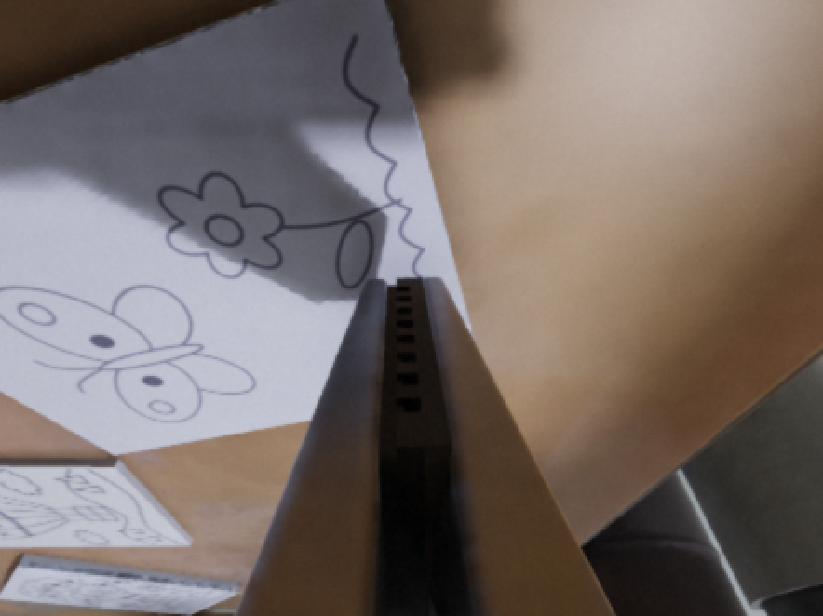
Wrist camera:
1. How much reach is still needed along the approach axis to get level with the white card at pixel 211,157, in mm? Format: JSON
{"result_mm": 9}
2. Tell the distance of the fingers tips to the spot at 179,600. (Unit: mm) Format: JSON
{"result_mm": 331}
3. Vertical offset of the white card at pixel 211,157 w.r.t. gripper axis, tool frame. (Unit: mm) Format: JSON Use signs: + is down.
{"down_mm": -29}
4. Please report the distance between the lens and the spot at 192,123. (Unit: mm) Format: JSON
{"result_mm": 61}
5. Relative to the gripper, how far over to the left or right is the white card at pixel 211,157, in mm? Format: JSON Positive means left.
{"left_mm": 30}
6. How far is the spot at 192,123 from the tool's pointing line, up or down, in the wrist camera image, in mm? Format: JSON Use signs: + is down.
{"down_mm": -34}
